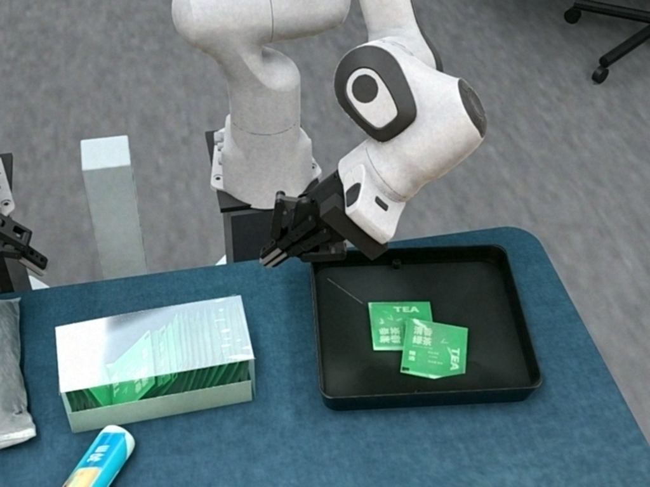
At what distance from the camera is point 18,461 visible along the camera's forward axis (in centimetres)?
116.6

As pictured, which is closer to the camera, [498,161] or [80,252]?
[80,252]

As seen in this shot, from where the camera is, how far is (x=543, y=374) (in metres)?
1.288

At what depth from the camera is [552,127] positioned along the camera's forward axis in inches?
112.72

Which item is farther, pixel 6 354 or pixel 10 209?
pixel 10 209

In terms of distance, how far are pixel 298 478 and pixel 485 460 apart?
0.241 m

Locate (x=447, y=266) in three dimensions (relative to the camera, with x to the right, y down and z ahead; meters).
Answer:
(0.187, 0.035, 1.418)

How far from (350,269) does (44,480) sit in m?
0.530

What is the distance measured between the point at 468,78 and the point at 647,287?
984mm

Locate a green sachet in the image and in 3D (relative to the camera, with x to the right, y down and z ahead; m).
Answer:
[447,355], at (0.172, 0.156, 1.294)

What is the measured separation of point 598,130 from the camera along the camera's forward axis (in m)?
2.858

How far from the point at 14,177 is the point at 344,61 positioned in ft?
5.941

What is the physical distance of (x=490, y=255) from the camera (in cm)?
142.0

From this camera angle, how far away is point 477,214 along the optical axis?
2576 millimetres

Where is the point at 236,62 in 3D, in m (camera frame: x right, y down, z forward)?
(-0.126, -0.257, 1.315)

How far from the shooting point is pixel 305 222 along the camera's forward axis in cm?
115.0

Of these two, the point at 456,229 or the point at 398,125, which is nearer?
the point at 398,125

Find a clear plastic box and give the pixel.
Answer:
(133,340)

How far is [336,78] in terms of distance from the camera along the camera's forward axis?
106.6 cm
